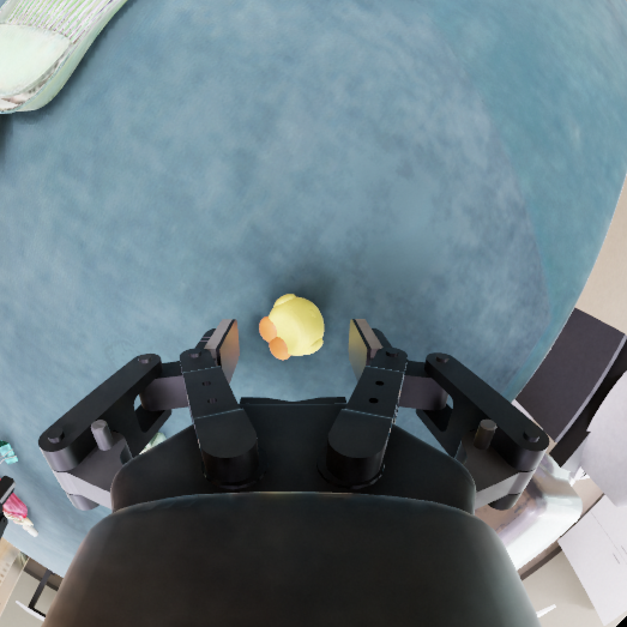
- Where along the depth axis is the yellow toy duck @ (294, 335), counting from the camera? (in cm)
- Close to 16.1 cm.
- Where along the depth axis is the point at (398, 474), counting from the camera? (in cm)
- Close to 6.0 cm.
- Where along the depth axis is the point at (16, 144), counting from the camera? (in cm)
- Close to 13.0 cm.
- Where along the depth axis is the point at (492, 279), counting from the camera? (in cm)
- Close to 18.6 cm.
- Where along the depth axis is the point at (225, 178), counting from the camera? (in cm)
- Close to 15.7 cm.
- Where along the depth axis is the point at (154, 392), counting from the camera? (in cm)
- Close to 10.2 cm.
